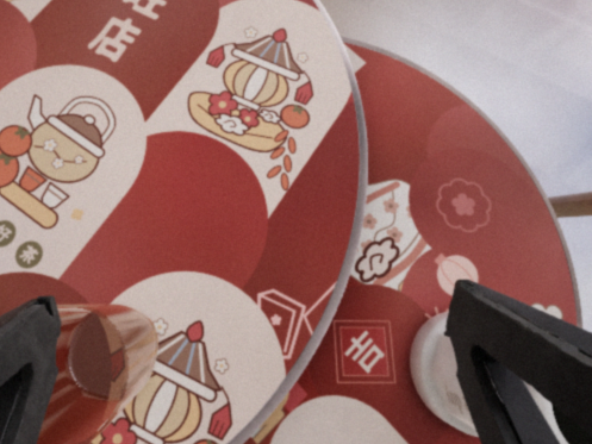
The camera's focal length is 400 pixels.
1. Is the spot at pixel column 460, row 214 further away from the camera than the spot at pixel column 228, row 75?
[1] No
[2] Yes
2
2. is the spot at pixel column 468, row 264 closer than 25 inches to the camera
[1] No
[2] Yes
2
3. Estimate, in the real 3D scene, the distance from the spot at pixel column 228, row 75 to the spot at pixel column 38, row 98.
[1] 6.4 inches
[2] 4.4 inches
1
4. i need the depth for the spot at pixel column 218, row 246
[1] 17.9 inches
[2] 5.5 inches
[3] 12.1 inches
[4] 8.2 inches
3
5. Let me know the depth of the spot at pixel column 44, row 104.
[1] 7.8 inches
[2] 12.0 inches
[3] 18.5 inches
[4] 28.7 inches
2
